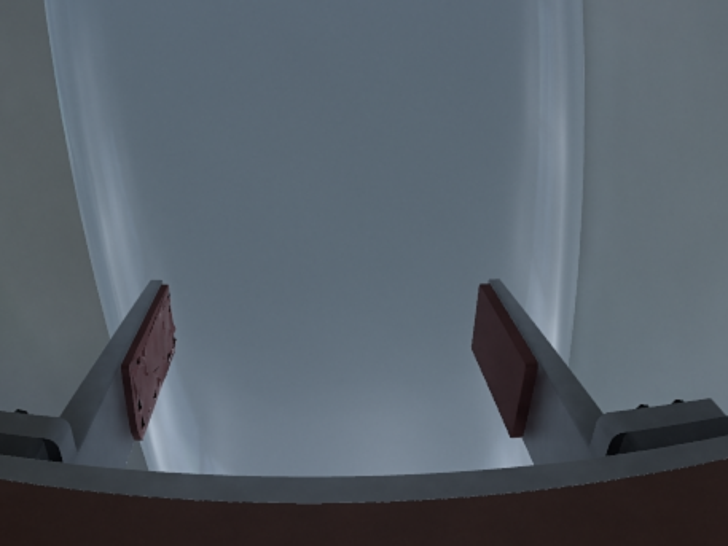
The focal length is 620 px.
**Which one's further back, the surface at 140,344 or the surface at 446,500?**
The surface at 140,344.

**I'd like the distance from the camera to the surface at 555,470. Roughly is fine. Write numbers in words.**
Eight centimetres.

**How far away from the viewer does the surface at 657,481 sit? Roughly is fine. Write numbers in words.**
Eight centimetres.

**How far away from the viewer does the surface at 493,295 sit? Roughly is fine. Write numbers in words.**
Sixteen centimetres.

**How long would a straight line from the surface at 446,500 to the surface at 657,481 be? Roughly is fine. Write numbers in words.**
Three centimetres.

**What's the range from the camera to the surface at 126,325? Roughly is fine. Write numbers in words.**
Fourteen centimetres.

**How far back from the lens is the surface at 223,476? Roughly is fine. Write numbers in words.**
Eight centimetres.

